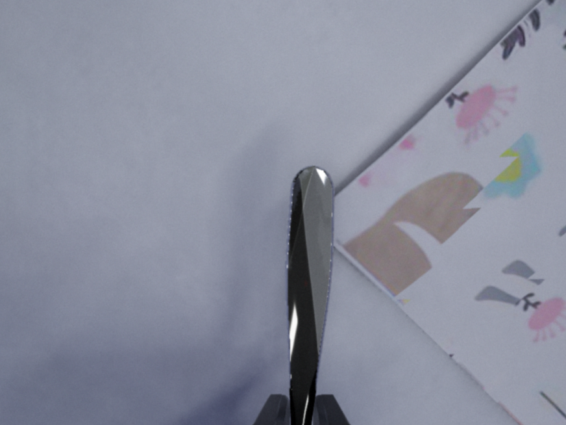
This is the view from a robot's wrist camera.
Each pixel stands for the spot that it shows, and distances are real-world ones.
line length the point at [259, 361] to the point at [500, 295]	4.0 in
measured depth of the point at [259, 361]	10.3 in
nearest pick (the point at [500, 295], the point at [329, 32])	The point at [329, 32]
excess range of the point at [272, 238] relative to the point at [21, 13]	1.2 in
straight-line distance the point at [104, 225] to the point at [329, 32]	4.3 in
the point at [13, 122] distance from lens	8.8 in
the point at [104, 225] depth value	9.4 in
